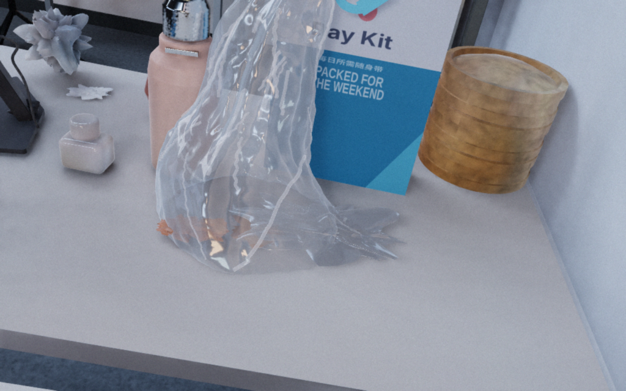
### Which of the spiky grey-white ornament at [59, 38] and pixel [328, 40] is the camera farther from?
the spiky grey-white ornament at [59, 38]

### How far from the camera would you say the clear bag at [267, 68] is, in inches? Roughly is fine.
21 in

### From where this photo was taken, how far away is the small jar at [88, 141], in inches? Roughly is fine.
24 in

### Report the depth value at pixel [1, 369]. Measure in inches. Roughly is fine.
47 in

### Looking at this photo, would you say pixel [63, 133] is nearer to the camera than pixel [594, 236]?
no

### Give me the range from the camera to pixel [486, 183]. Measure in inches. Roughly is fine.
28 in

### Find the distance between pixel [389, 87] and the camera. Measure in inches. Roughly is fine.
24 in

